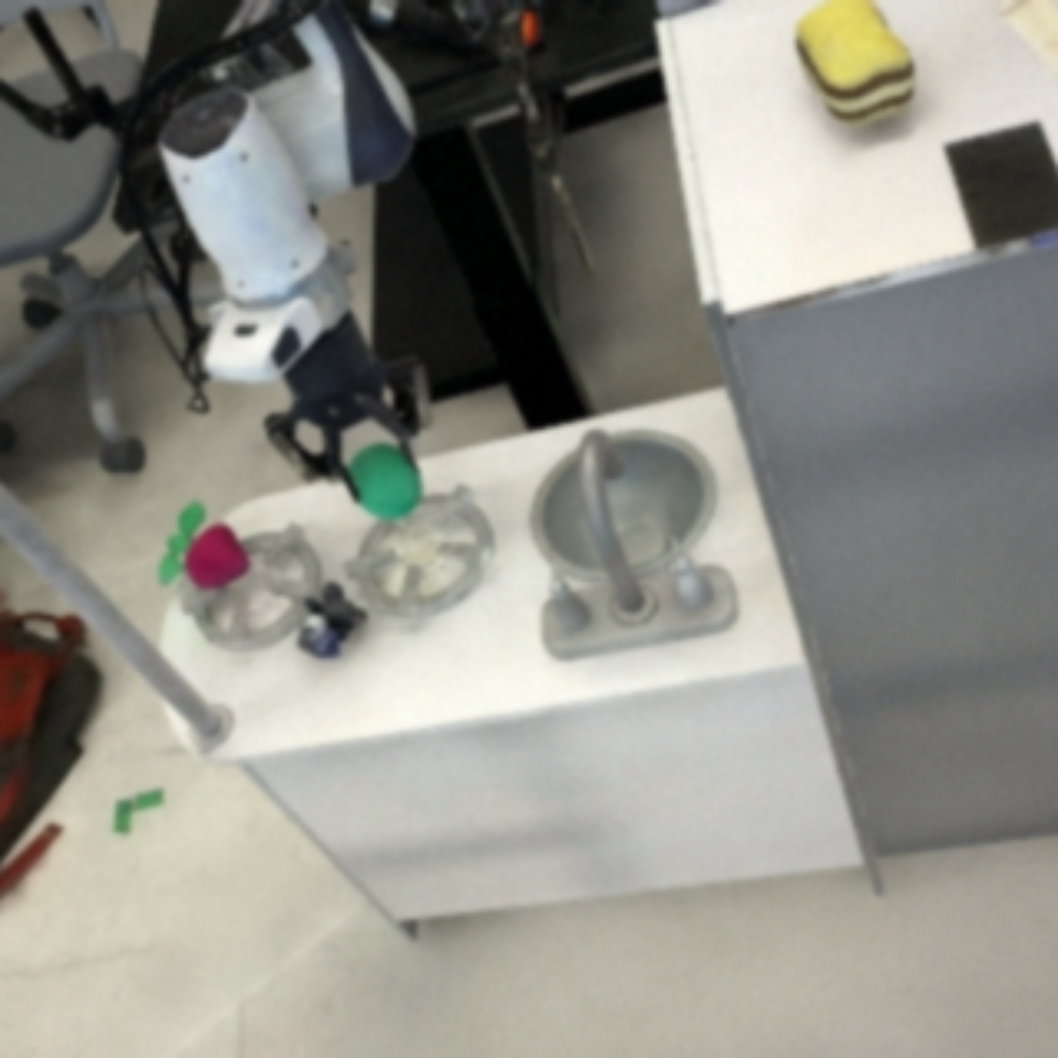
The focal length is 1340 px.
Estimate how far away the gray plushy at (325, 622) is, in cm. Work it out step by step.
Actual size ≈ 5.9 cm
Edges: (304, 650), (345, 598)
Size in the image = √((345 - 304)² + (650 - 598)²) = 66 px
Distance = focal length · actual size / size in the image = 1340 · 5.9 / 66 = 119.8 cm
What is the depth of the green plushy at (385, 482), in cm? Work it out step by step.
Actual size ≈ 6.5 cm
Edges: (385, 443), (385, 519)
Size in the image = 519 - 443 = 76 px
Distance = focal length · actual size / size in the image = 1340 · 6.5 / 76 = 114.6 cm
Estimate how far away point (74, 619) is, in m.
1.974
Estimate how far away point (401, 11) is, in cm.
124.7
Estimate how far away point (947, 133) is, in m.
0.752
